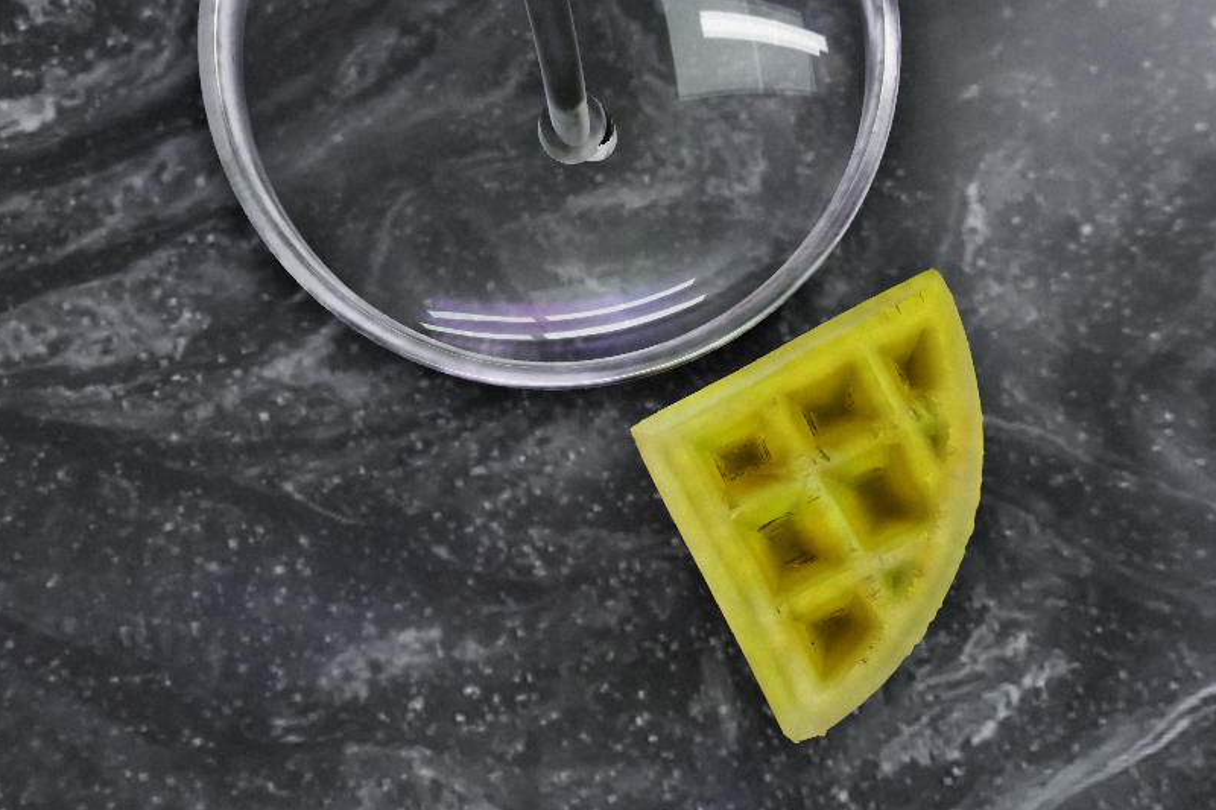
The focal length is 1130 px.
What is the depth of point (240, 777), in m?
0.278
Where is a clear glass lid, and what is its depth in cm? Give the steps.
Position in the image: (506, 52)
Endpoints: (202, 90), (898, 90)
Size in pixels = 898 - 202 = 696 px
True size: about 16.7 cm
Depth = focal length * true size / size in pixels = 1130 * 16.7 / 696 = 27.1 cm
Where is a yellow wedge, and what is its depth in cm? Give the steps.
Position in the image: (880, 427)
Endpoints: (781, 346), (927, 629)
Size in pixels = sqrt((927 - 781)^2 + (629 - 346)^2) = 318 px
True size: about 7.2 cm
Depth = focal length * true size / size in pixels = 1130 * 7.2 / 318 = 25.6 cm
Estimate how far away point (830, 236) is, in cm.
27.1
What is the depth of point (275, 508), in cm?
27.9
